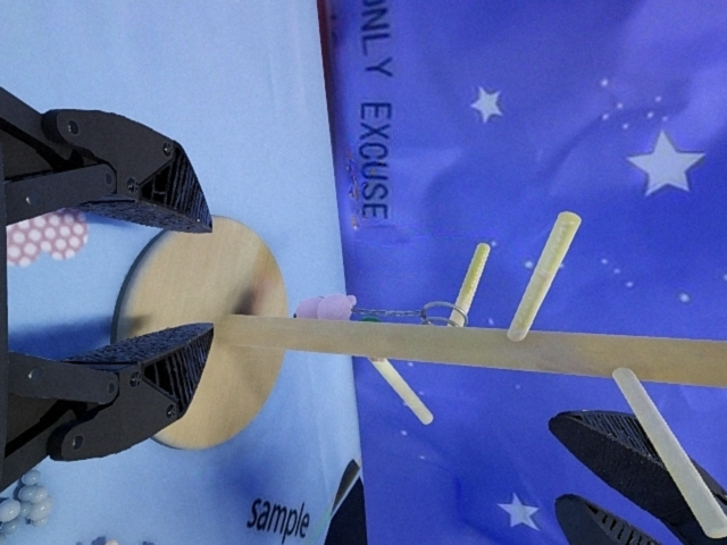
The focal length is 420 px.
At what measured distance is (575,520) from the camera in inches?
6.08

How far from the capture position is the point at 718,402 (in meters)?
0.311

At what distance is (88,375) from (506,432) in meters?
0.373

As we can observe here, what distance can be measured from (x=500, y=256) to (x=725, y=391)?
19.0 centimetres

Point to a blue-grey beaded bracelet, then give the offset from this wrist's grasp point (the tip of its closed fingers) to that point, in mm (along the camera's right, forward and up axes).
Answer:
[39, 504], offset (-53, -34, -89)

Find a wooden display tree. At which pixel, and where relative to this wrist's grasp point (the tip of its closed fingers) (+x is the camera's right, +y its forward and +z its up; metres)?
[249,325], offset (0.007, 0.049, -0.029)

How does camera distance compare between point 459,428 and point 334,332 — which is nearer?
point 334,332

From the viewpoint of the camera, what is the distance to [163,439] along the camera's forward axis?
0.718ft

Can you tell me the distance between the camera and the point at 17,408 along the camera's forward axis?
0.096 meters

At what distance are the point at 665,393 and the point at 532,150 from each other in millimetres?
221

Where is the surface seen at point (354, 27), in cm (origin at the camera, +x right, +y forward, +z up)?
(-0.8, 38.7, 22.7)

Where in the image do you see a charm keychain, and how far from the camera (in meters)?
(343,307), 0.246 meters

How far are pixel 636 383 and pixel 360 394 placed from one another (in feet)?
1.136

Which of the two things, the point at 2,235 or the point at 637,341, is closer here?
the point at 2,235

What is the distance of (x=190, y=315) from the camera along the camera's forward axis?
23.3cm

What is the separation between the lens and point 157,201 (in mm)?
140

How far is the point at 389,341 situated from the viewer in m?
0.213

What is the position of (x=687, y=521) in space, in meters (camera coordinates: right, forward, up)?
(0.155, 0.199, -0.119)

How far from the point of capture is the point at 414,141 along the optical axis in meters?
0.397

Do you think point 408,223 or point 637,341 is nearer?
point 637,341
